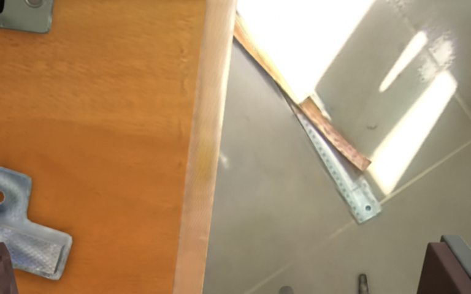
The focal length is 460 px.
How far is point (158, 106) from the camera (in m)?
0.185
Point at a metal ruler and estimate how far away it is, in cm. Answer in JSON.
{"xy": [346, 180], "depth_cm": 66.1}
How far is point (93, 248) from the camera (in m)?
0.188
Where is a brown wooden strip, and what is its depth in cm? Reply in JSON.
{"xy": [308, 103], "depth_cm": 65.3}
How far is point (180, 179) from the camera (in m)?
0.186
